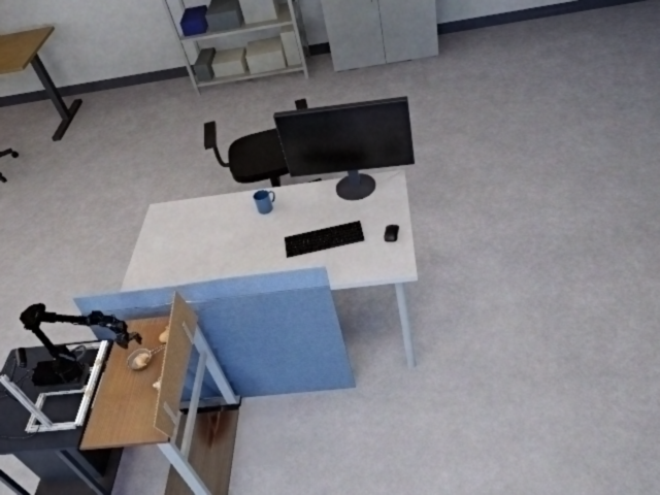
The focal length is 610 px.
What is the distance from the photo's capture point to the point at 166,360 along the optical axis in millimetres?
2282

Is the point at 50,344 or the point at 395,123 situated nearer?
the point at 50,344

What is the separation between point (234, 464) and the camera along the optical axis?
9.482ft

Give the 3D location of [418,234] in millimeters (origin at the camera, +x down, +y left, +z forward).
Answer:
(-79, -541, 3763)

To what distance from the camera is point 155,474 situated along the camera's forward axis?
2.928 meters

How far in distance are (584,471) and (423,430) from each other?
27.35 inches

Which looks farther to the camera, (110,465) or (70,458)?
(110,465)

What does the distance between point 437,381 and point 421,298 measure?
1.770ft

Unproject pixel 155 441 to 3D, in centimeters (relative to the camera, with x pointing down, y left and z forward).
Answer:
(70.8, 63.6, 223.2)

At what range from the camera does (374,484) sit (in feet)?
8.860

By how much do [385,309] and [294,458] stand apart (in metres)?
0.955

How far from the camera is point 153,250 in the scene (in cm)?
297.6

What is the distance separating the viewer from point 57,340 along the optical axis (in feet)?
12.071

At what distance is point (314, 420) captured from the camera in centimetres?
298.1

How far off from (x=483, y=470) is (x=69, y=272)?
2.925m

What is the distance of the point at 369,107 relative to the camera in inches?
105.01

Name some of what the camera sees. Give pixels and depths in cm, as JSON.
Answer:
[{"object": "blue mug", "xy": [261, 203], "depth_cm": 296.1}, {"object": "black computer keyboard", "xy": [348, 233], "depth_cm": 278.8}, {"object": "silver metal pot", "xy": [133, 357], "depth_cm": 251.8}]

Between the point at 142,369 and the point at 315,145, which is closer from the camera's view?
the point at 142,369
